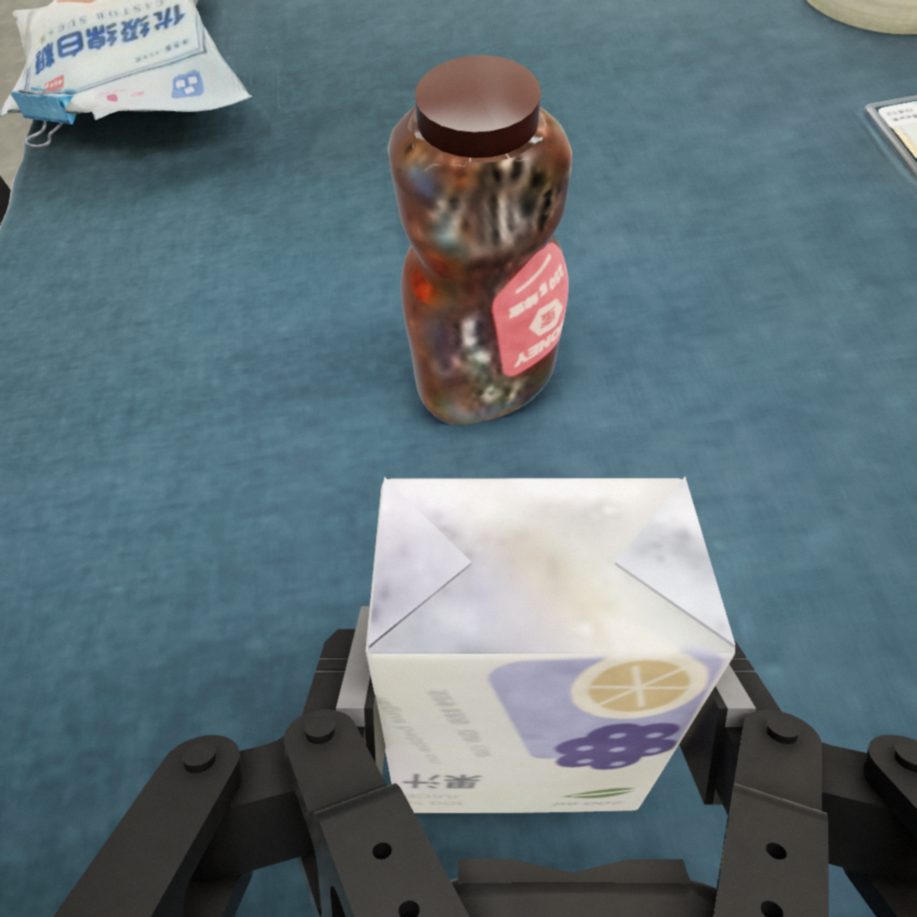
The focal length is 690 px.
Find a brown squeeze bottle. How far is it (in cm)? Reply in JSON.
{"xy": [461, 154], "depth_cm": 20.0}
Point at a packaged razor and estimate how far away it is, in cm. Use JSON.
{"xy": [901, 122], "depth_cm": 39.3}
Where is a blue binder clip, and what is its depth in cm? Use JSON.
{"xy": [38, 104], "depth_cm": 39.5}
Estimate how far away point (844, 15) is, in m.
0.449
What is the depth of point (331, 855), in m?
0.088
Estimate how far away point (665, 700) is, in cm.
12.7
